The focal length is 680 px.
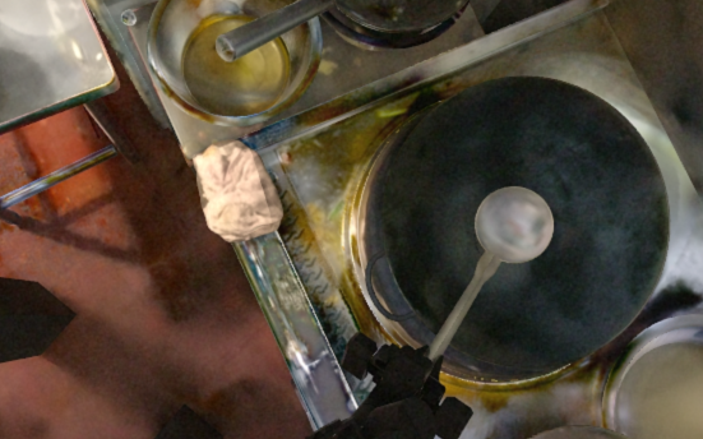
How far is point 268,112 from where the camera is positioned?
1.060 meters

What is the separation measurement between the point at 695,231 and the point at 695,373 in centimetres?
25.7

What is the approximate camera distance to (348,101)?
3.875 ft

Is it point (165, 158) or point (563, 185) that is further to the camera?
point (165, 158)

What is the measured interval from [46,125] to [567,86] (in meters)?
1.457

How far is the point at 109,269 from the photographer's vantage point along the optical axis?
1.867m

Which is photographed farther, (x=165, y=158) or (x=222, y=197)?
(x=165, y=158)

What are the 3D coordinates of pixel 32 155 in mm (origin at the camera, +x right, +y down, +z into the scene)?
(-890, -180, 1882)

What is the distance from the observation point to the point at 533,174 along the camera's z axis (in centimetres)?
114.4

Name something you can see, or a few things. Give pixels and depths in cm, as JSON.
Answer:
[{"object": "long-handled steel ladle", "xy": [528, 232], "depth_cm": 108.1}, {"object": "beige cloth rag", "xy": [225, 186], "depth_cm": 110.7}]

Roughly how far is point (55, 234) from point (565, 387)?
138.5 centimetres

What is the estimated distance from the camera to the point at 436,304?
1068 millimetres

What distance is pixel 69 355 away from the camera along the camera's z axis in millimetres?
1824

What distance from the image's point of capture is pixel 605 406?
113.9 centimetres

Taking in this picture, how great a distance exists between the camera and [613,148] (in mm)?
1091

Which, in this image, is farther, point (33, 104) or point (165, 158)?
point (165, 158)

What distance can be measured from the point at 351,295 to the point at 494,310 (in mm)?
243

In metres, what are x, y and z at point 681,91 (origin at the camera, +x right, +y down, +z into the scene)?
(0.578, -0.224, 1.207)
